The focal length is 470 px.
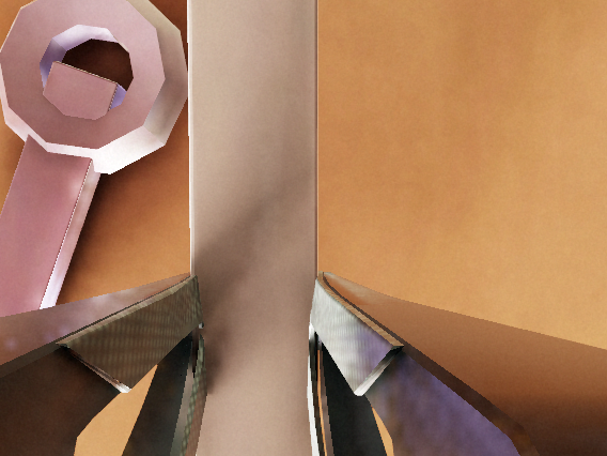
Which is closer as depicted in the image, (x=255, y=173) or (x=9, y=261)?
(x=255, y=173)

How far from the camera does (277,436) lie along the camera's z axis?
0.093 m

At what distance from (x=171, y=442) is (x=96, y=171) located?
4.92 inches

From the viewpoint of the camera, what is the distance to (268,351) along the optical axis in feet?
0.301

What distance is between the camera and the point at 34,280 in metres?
0.165

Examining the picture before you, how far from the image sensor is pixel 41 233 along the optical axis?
0.541ft

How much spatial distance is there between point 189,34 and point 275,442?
81 mm

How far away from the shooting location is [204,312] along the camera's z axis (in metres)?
0.090

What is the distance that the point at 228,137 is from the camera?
3.51 inches

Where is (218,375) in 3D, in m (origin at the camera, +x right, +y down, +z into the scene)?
(-0.017, 0.029, 0.091)

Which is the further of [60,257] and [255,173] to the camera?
[60,257]

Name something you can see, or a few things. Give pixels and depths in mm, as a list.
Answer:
- spanner (57, 184): 165 mm

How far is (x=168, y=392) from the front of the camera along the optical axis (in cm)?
8.2

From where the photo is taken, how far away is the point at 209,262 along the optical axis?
3.55 inches

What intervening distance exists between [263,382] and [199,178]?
0.042m

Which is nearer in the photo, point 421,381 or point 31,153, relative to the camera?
point 421,381

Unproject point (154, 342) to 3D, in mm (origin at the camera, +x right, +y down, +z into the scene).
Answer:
(-19, 15, 60)

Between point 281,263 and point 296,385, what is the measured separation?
0.024m
